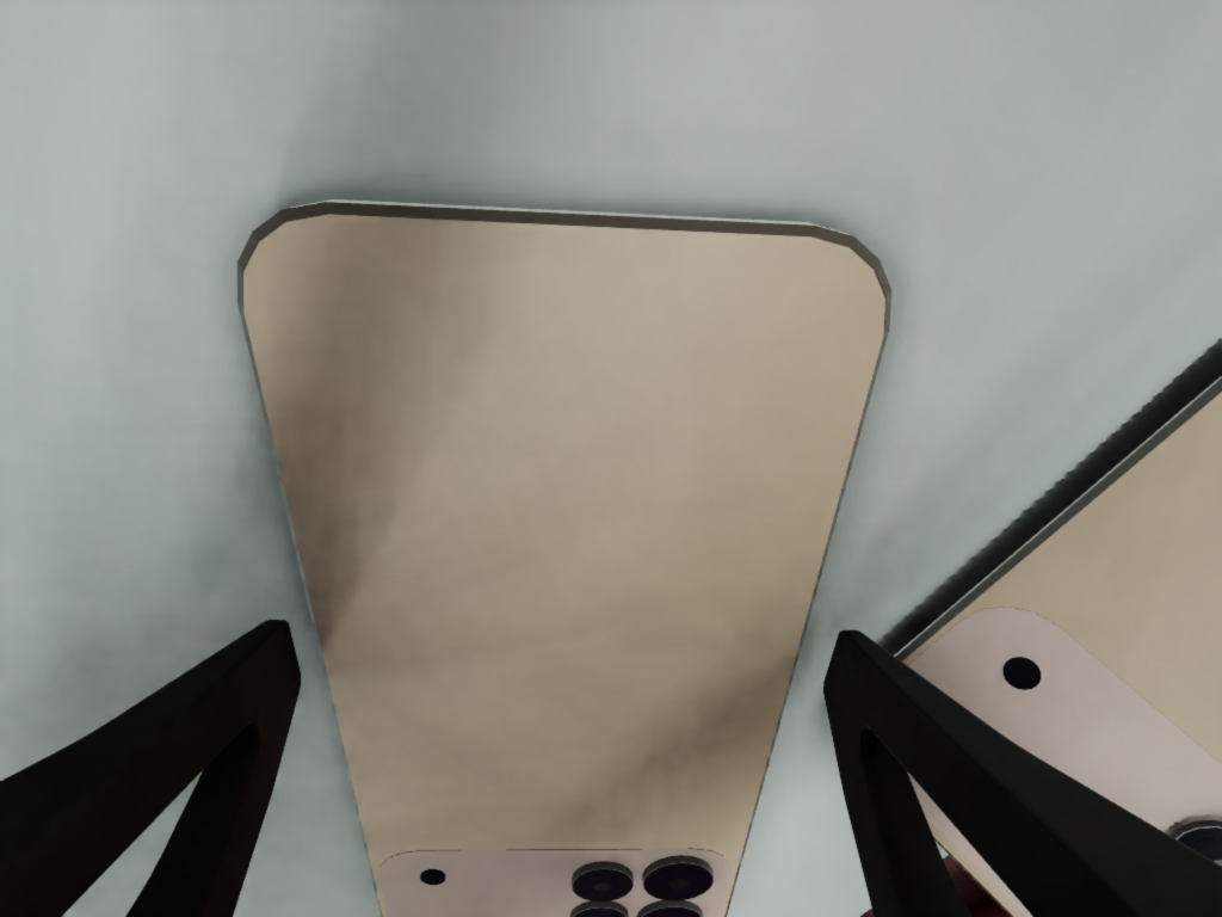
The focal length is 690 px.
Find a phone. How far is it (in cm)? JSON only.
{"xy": [679, 408], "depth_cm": 9.0}
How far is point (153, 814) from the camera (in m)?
0.075
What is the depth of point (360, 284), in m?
0.080
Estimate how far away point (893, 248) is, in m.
0.088
